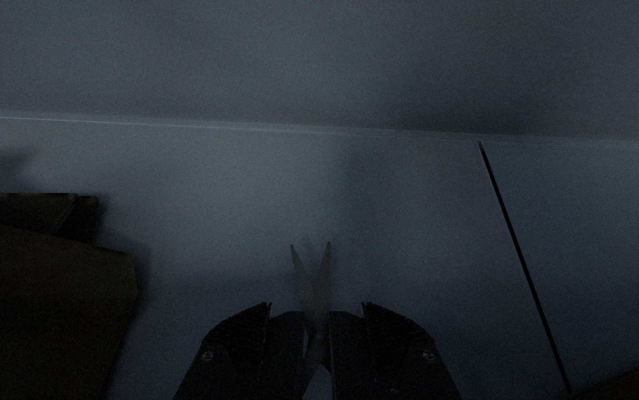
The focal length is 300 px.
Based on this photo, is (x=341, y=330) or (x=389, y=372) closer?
(x=389, y=372)

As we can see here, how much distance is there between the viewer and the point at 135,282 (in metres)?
0.203

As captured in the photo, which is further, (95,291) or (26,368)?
(95,291)

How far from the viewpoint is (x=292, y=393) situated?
0.090 metres

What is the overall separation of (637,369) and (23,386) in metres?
0.344

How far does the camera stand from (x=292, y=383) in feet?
0.312

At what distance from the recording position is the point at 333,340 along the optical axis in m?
0.125

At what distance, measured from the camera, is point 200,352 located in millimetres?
110

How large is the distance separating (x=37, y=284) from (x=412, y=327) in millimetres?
205

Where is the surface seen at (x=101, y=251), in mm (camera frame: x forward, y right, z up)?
(202, -146, -34)

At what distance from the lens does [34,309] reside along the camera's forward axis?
0.169m

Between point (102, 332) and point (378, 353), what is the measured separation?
0.175 meters

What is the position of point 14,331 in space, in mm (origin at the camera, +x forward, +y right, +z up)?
(163, -165, -71)

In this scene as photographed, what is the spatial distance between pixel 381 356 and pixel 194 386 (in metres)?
0.063

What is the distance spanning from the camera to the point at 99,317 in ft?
0.615

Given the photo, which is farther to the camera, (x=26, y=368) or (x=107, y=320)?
(x=107, y=320)

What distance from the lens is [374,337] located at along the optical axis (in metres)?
0.119

